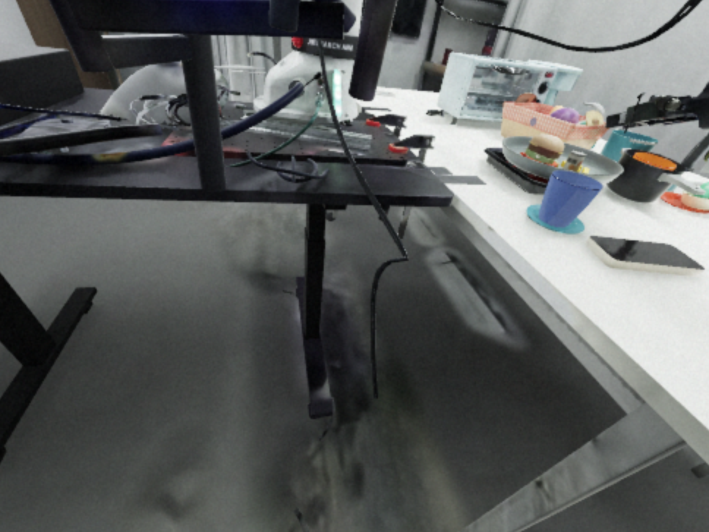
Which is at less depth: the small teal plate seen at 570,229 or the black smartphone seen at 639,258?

the black smartphone

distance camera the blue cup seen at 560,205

20.5 inches

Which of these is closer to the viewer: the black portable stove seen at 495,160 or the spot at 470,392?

the black portable stove seen at 495,160

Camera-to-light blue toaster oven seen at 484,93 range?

41.3 inches

